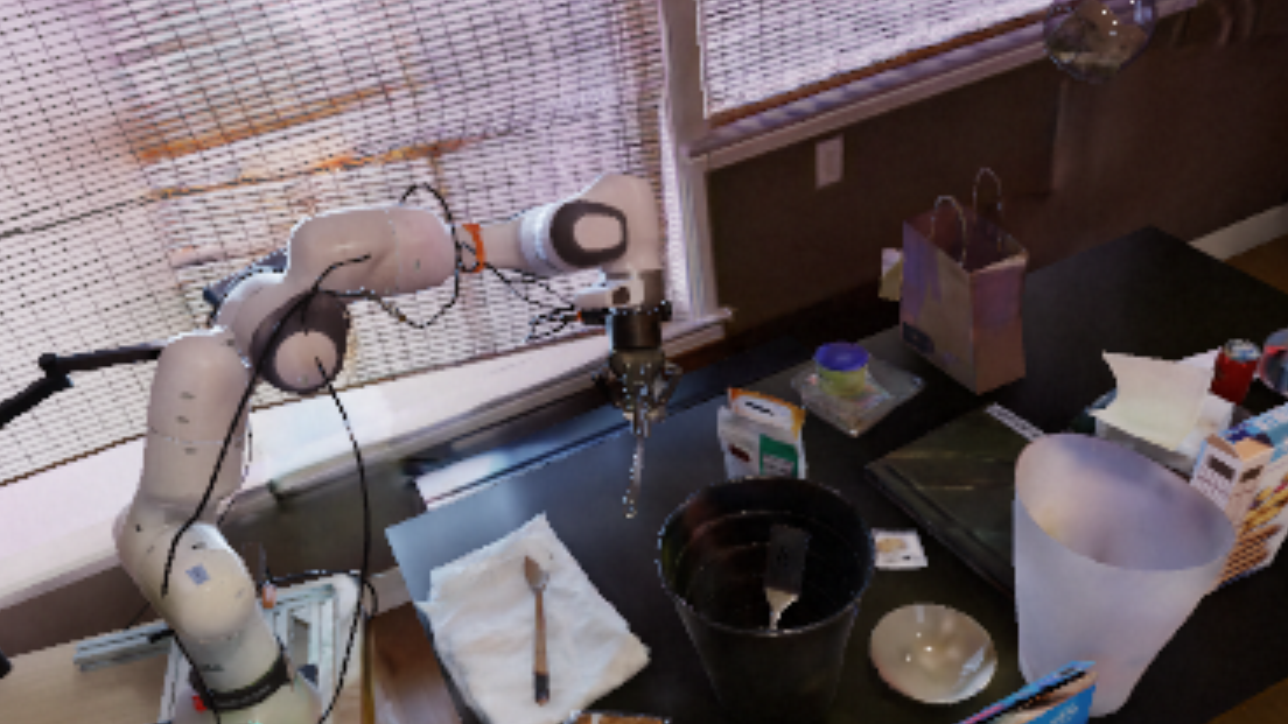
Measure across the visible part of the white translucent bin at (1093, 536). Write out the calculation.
True size ≈ 33.7 cm
Edge pixels: (1022, 674), (1151, 460)
Size in the image = √((1151 - 1022)² + (674 - 460)²) = 250 px
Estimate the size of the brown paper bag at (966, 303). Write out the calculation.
True size ≈ 35.2 cm
Edge pixels: (922, 213), (1007, 384)
Size in the image = √((1007 - 922)² + (384 - 213)²) = 191 px
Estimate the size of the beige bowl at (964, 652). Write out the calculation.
True size ≈ 15.8 cm
Edge pixels: (892, 612), (976, 695)
Size in the image = √((976 - 892)² + (695 - 612)²) = 118 px
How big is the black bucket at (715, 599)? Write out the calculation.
True size ≈ 31.6 cm
Edge pixels: (720, 698), (793, 475)
Size in the image = √((793 - 720)² + (698 - 475)²) = 235 px
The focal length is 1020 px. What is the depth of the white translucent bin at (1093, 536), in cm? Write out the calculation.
Depth = focal length · true size / size in the image = 1020 · 33.7 / 250 = 137.5 cm
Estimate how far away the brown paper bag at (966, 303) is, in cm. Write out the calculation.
Depth = focal length · true size / size in the image = 1020 · 35.2 / 191 = 188.0 cm
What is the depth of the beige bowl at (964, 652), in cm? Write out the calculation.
Depth = focal length · true size / size in the image = 1020 · 15.8 / 118 = 136.6 cm
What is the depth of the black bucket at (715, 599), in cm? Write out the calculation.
Depth = focal length · true size / size in the image = 1020 · 31.6 / 235 = 137.2 cm
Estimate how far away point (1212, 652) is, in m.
1.399
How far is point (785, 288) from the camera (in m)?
2.641
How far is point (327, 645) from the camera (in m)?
1.575
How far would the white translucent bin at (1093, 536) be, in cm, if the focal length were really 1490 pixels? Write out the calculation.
Depth = focal length · true size / size in the image = 1490 · 33.7 / 250 = 200.9 cm
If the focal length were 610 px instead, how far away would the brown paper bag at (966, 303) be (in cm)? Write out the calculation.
Depth = focal length · true size / size in the image = 610 · 35.2 / 191 = 112.4 cm
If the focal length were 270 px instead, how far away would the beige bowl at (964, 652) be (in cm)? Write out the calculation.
Depth = focal length · true size / size in the image = 270 · 15.8 / 118 = 36.2 cm
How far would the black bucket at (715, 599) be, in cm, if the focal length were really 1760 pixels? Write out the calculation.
Depth = focal length · true size / size in the image = 1760 · 31.6 / 235 = 236.7 cm
